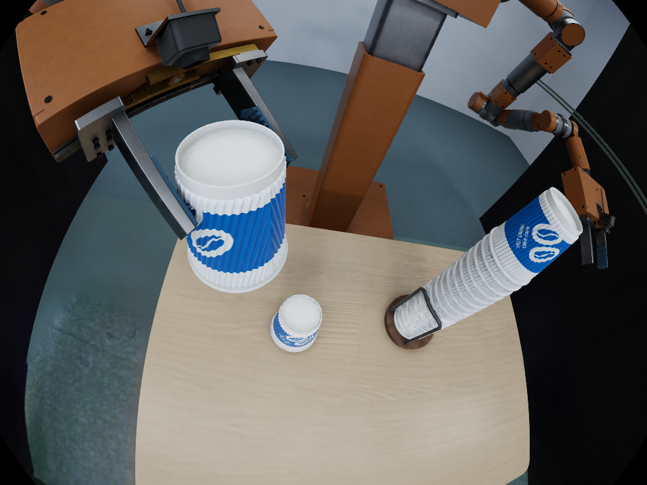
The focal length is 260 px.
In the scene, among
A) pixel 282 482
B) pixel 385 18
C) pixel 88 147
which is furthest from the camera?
pixel 385 18

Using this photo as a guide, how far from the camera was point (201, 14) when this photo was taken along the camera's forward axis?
74mm

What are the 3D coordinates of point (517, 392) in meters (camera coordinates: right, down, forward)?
(0.451, 0.349, 0.414)

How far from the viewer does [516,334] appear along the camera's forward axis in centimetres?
49.9

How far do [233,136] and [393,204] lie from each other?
1.465m

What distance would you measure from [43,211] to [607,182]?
2.717 m

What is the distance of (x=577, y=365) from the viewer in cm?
73.7

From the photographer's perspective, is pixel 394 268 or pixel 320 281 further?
pixel 394 268

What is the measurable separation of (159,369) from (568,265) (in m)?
1.652

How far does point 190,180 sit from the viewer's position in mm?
102

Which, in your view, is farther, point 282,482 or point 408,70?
point 408,70

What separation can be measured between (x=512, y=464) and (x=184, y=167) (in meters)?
0.753

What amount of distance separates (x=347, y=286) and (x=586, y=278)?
51.19 inches

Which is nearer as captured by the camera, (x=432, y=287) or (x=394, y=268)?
(x=432, y=287)

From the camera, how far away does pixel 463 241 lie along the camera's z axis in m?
1.494

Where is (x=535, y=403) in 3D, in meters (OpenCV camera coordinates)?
(1.194, 0.908, 0.907)

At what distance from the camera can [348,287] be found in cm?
47.6

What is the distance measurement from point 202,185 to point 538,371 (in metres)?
1.709

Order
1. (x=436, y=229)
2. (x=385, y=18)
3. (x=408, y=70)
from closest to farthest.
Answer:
(x=385, y=18)
(x=408, y=70)
(x=436, y=229)

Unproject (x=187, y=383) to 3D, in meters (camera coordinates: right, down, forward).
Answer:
(-0.211, 0.219, 0.322)

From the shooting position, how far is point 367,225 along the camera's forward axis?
1.024 metres

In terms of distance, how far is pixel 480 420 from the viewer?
14.57 inches

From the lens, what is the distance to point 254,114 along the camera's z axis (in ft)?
0.462
